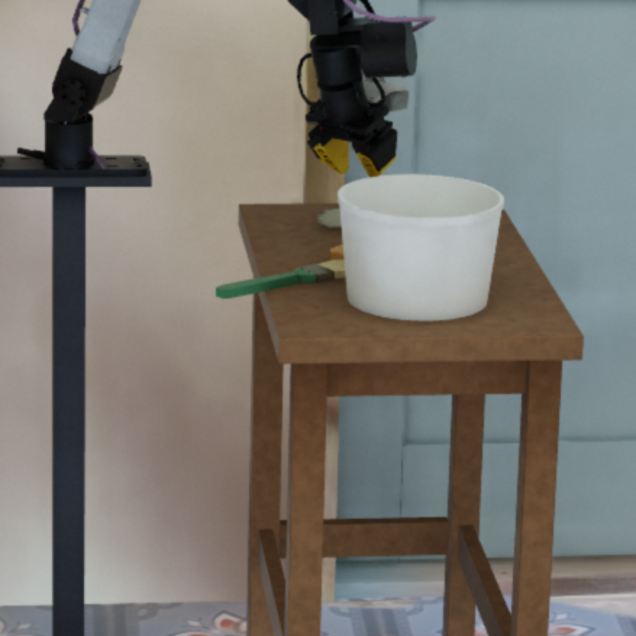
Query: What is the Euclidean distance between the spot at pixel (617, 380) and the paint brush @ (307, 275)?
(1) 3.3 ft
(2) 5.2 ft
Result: 1
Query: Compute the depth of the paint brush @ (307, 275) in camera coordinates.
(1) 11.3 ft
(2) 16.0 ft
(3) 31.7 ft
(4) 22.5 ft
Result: 1
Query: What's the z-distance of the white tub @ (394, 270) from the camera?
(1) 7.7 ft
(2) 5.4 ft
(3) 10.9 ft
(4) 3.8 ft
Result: 3
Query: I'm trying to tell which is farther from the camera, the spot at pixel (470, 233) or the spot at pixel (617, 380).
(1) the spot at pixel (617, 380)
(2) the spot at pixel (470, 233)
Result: 1
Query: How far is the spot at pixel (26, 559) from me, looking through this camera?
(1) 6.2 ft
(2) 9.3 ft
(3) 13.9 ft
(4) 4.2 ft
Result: 3
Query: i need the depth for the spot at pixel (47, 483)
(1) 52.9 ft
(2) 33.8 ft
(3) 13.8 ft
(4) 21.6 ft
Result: 3
